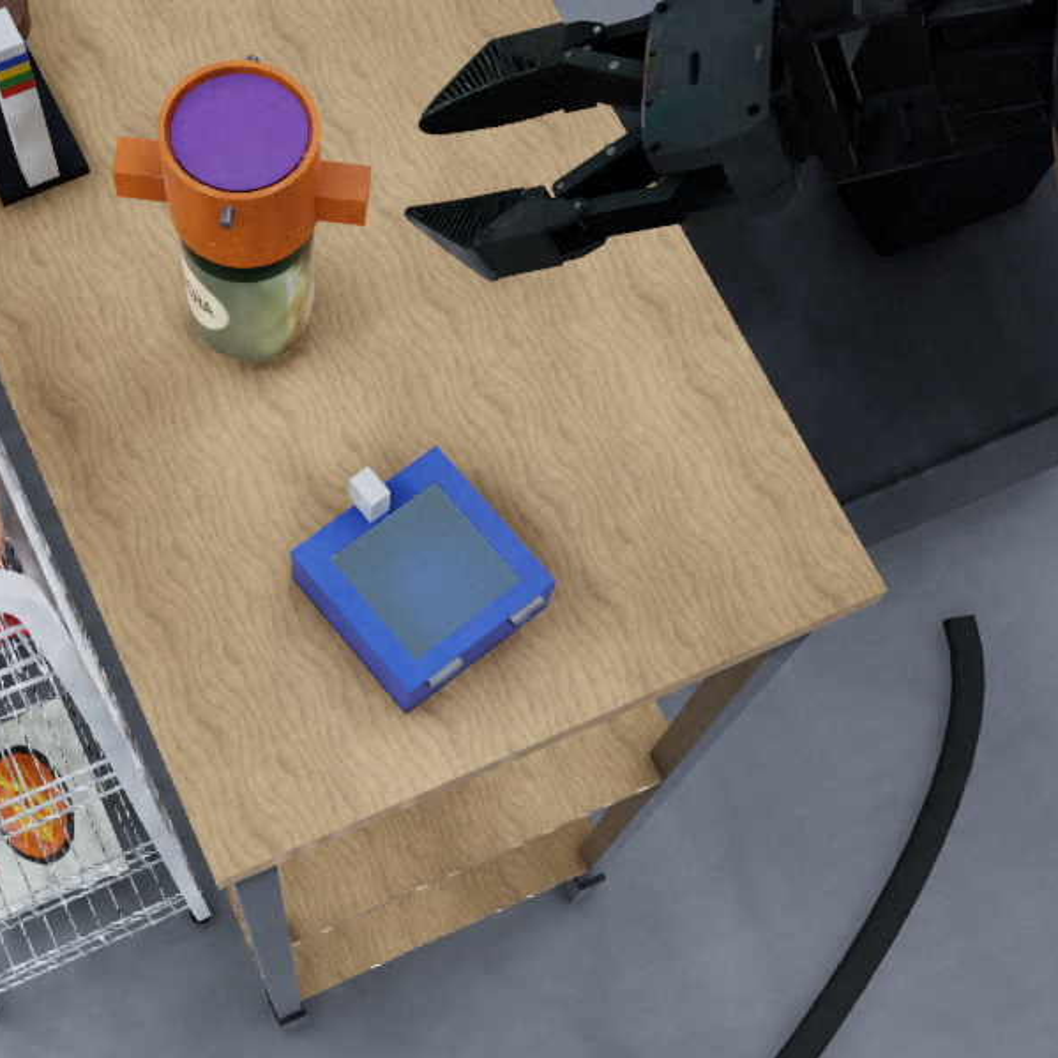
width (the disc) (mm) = 63
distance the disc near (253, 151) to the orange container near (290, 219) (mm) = 36
